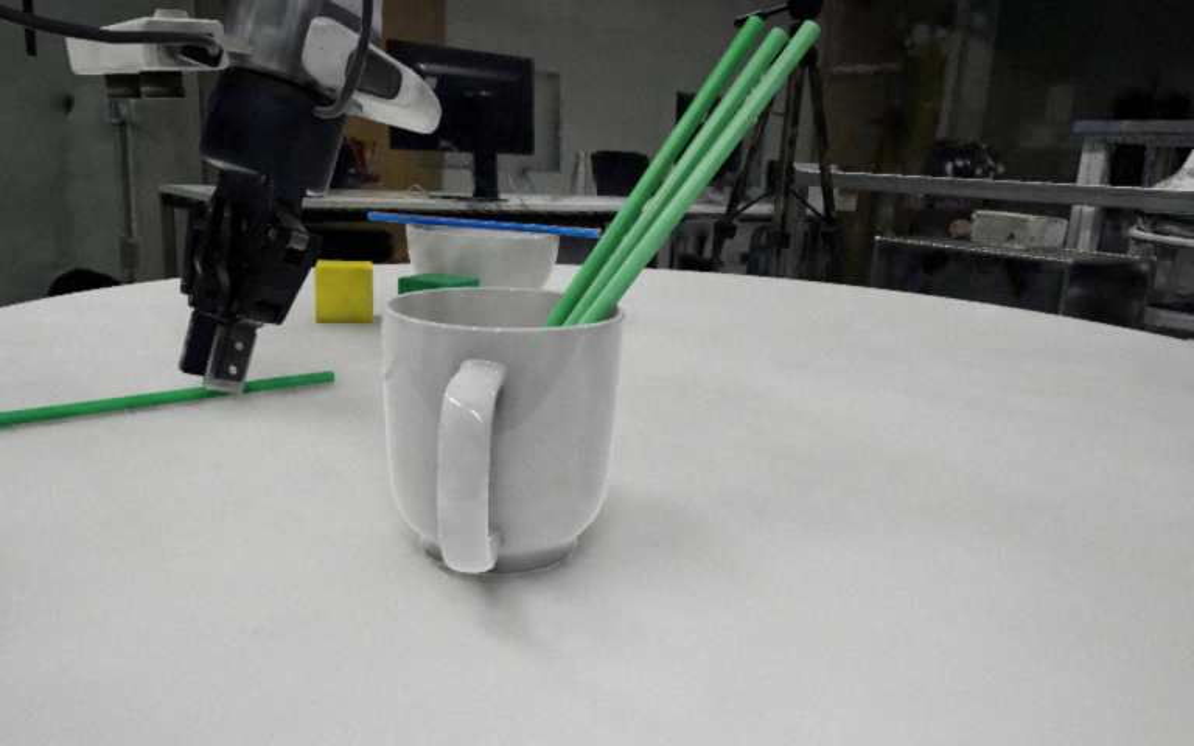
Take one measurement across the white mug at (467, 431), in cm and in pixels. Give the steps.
Physical size ≈ 8.4 cm
Edges: (385, 431), (615, 431)
Size in pixels = 615 − 385 = 230 px
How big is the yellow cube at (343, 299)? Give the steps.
Physical size ≈ 5.6 cm
Edges: (343, 261), (343, 322)
Size in pixels = 322 − 261 = 61 px
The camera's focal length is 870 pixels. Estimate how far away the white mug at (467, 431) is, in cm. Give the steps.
Depth = focal length × physical size / size in pixels = 870 × 8.4 / 230 = 31.8 cm
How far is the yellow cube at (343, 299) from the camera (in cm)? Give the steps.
Depth = focal length × physical size / size in pixels = 870 × 5.6 / 61 = 79.9 cm
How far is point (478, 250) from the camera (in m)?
0.798
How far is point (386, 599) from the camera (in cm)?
30.2
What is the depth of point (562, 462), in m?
0.305
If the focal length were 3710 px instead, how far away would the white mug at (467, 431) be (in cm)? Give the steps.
Depth = focal length × physical size / size in pixels = 3710 × 8.4 / 230 = 135.5 cm
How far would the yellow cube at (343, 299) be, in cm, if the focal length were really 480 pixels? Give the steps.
Depth = focal length × physical size / size in pixels = 480 × 5.6 / 61 = 44.1 cm
